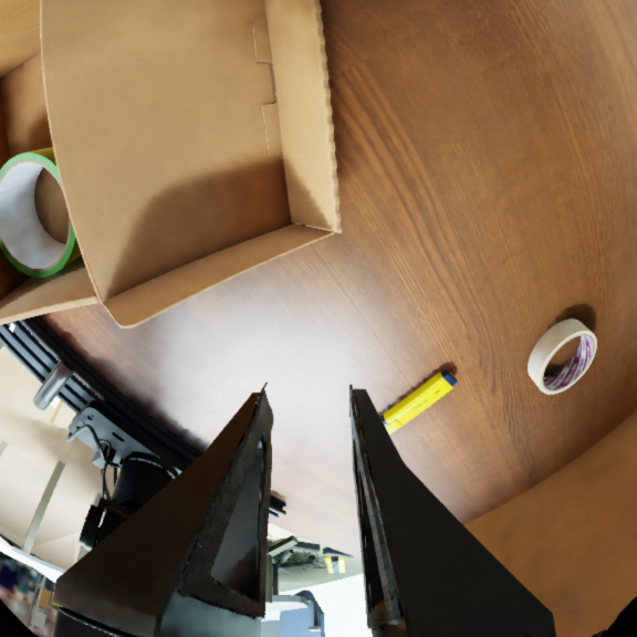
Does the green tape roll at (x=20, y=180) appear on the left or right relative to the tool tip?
left
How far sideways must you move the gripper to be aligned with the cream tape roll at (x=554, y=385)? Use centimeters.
right 27.9 centimeters
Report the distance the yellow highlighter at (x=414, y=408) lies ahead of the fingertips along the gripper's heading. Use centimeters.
14.3 centimeters
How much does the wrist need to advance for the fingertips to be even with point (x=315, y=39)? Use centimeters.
13.3 centimeters
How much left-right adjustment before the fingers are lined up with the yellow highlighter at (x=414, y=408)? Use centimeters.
right 9.4 centimeters
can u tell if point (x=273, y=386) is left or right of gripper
left
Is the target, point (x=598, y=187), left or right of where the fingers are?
right
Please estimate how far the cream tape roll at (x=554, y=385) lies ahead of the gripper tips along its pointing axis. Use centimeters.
15.5 centimeters
